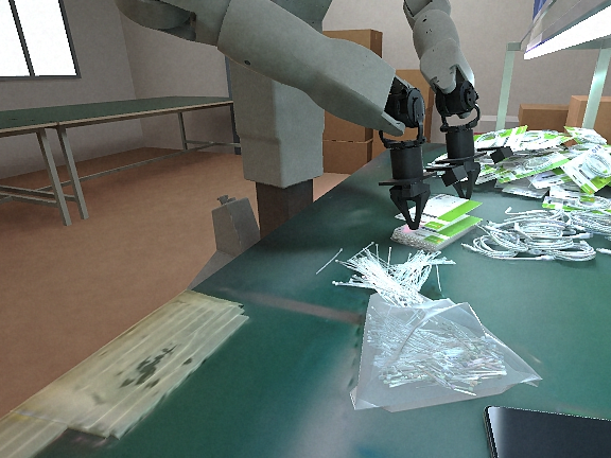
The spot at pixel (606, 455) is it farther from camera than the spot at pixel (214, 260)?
Nope
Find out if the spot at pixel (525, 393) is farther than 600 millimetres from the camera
Nope
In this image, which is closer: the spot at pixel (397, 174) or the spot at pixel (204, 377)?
The spot at pixel (204, 377)
